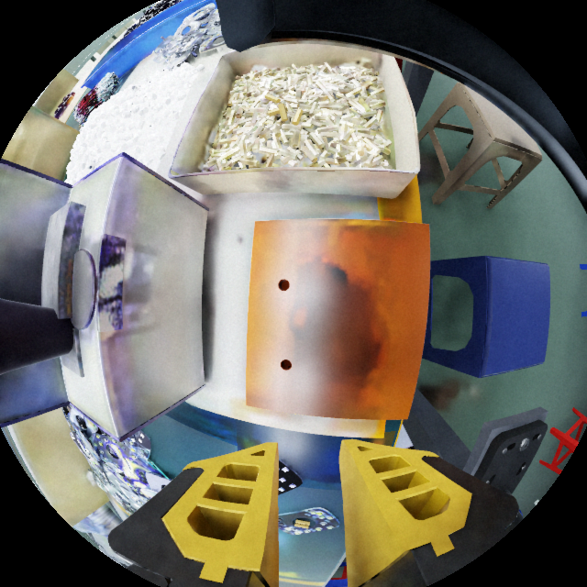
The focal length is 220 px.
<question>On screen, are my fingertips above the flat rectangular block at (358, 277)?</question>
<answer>No</answer>
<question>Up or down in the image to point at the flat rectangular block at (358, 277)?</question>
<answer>Up</answer>
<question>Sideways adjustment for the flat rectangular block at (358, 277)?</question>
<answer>Right by 2.8 cm</answer>
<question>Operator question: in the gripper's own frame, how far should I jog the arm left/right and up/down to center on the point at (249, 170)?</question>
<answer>Left by 2.9 cm, up by 12.0 cm</answer>
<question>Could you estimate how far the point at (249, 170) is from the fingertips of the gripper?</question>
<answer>13.0 cm</answer>
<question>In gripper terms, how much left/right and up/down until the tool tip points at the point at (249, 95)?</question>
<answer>Left by 4.1 cm, up by 20.6 cm</answer>
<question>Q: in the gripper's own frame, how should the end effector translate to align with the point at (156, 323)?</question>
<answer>Left by 7.4 cm, up by 4.4 cm</answer>
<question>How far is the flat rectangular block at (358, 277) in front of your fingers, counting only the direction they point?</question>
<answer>5.1 cm</answer>
